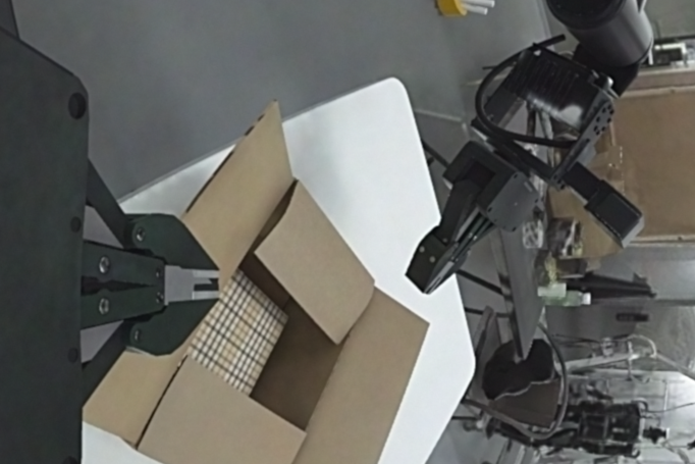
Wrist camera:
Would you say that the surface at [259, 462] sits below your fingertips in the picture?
yes
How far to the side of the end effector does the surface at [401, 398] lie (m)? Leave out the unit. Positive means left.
-0.07
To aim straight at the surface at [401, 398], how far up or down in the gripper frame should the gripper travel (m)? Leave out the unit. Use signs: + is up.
-0.11
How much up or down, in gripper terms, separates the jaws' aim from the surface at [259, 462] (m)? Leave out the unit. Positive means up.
-0.13
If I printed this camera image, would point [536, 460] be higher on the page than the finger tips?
no
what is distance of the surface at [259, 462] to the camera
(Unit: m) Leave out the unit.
0.28
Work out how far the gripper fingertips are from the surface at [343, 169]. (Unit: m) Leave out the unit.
0.39
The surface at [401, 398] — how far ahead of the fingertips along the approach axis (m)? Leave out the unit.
0.24
